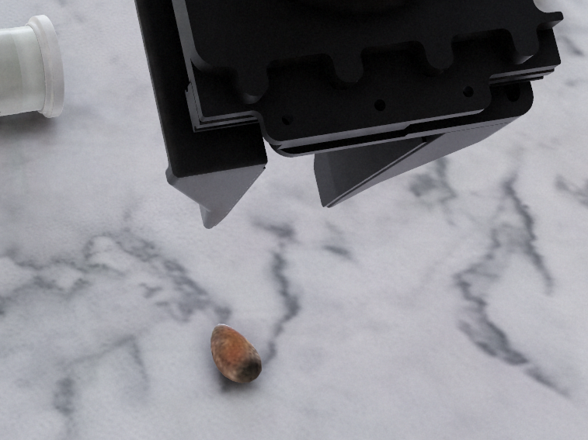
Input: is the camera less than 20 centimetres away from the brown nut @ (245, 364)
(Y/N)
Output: N
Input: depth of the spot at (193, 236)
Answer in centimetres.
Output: 42.5 centimetres
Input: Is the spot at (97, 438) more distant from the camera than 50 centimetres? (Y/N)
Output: N
